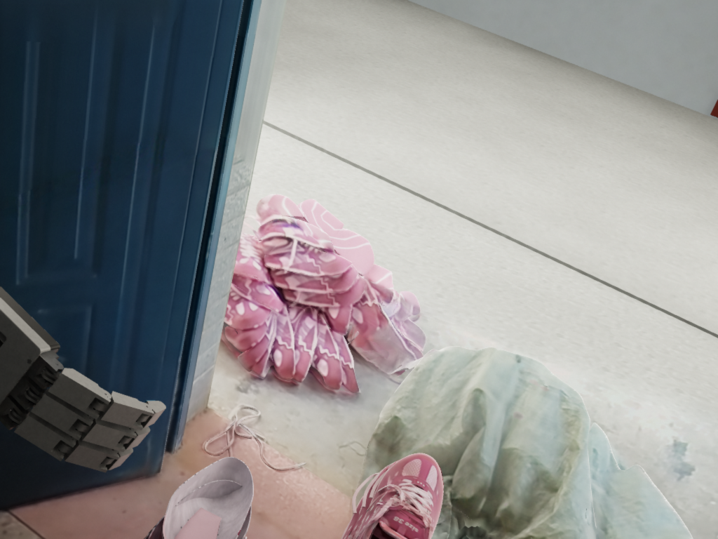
distance from camera to the pale pink lace near <235, 424> (m) ... 1.8
the point at <22, 103> ↔ the pale pink lace near <235, 424> distance (m) ... 0.9
d(the point at <537, 394>, the point at <256, 331>) (m) ... 0.7
the point at <465, 518> distance from the point at <228, 448> (m) ... 0.5
depth of the point at <465, 518> (m) ... 1.6
the point at <226, 36> ↔ the point at <112, 336> distance (m) ... 0.6
